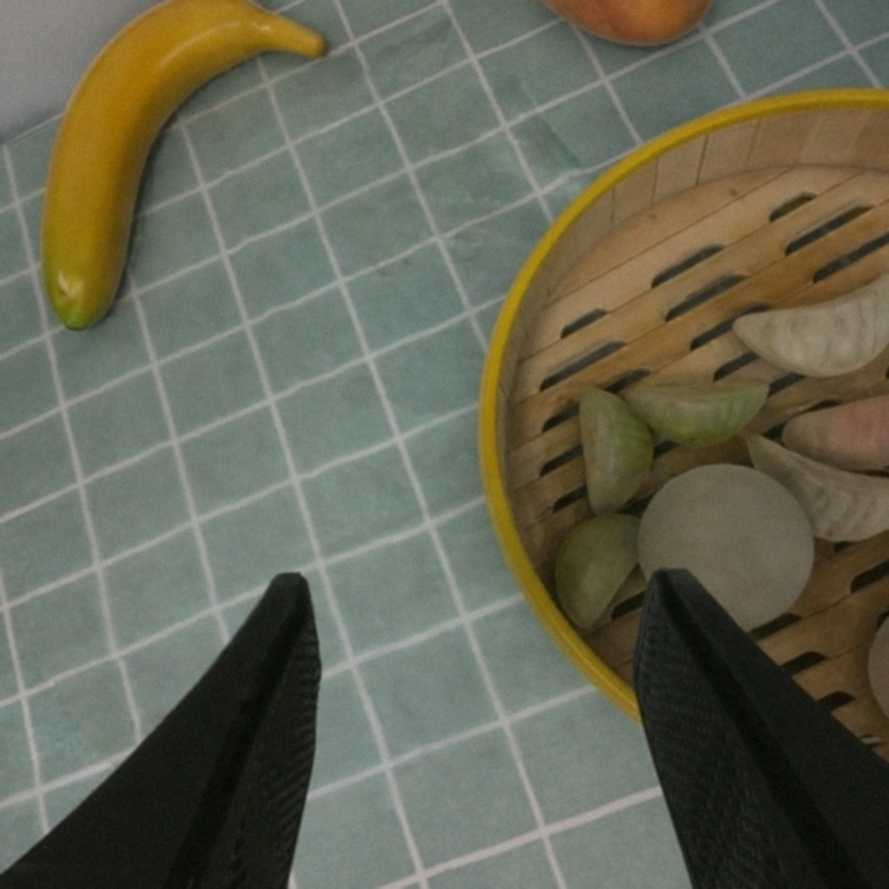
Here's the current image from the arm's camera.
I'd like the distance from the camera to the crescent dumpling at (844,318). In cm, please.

Approximately 23.3 cm

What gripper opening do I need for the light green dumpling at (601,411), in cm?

Approximately 2.3 cm

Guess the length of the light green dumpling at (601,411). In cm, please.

Approximately 3.8 cm

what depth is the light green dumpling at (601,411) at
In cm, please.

Approximately 25.1 cm

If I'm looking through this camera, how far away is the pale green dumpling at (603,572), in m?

Approximately 0.240 m

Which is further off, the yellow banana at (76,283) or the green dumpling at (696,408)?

The yellow banana

